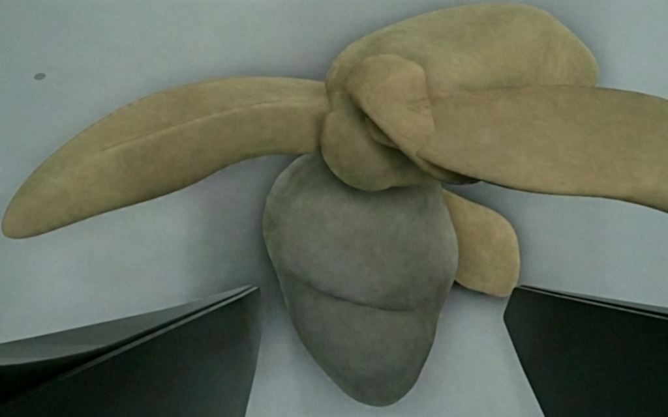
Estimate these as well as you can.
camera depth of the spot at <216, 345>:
7 centimetres.
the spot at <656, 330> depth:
6 centimetres.
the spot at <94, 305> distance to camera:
12 centimetres.
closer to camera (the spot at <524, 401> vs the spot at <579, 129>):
The spot at <579, 129>.
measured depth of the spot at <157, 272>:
12 centimetres.
